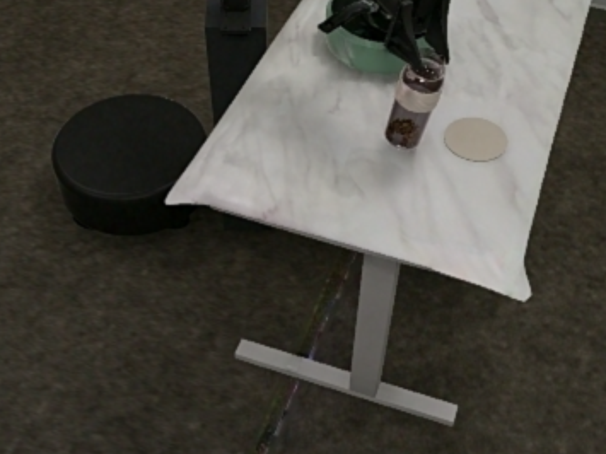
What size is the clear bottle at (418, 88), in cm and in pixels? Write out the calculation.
Actual size: about 20.3 cm
Edge pixels: (398, 149), (432, 47)
Size in the image = sqrt((432 - 398)^2 + (149 - 47)^2) = 108 px
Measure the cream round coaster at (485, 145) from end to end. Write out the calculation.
Actual size: about 12.6 cm
Edge pixels: (443, 139), (506, 139)
Size in the image = 506 - 443 = 63 px
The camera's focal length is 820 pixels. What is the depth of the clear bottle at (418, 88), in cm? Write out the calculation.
Depth = focal length * actual size / size in the image = 820 * 20.3 / 108 = 154.1 cm
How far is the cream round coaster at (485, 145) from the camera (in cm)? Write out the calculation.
Depth = focal length * actual size / size in the image = 820 * 12.6 / 63 = 164.0 cm
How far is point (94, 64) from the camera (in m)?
2.911
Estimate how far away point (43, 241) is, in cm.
239.7
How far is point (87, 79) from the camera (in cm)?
285.8
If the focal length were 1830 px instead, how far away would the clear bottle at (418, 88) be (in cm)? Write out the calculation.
Depth = focal length * actual size / size in the image = 1830 * 20.3 / 108 = 344.0 cm
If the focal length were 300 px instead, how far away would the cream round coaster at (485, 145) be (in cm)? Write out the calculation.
Depth = focal length * actual size / size in the image = 300 * 12.6 / 63 = 60.0 cm
